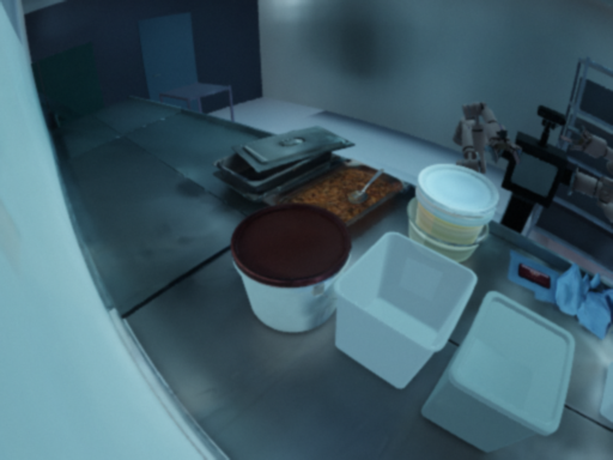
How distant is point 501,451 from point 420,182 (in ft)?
2.641

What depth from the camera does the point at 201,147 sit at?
169.3 centimetres

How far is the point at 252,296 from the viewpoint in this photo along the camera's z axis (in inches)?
27.64

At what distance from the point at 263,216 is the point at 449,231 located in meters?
0.568

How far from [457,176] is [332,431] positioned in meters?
0.876

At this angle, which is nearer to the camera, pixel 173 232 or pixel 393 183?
pixel 173 232

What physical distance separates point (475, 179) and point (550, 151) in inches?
24.35

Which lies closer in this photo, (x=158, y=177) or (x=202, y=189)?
(x=202, y=189)

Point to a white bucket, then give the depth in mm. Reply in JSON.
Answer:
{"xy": [309, 300], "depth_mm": 651}

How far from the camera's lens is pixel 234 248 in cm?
66.6

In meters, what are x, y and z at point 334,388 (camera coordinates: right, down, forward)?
(0.065, 0.366, 0.618)

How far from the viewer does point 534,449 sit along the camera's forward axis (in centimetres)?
41.9

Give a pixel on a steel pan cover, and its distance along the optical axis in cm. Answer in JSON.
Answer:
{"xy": [275, 153], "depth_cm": 126.0}

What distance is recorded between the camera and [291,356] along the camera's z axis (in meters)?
0.687

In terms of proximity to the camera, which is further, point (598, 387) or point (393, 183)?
point (393, 183)

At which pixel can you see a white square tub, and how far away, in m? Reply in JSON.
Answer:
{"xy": [393, 285], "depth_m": 0.766}

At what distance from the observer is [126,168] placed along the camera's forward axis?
5.050 ft

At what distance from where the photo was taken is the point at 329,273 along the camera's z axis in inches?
24.11

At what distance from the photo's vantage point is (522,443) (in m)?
0.441

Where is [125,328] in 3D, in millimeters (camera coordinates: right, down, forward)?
(-482, 263, 659)
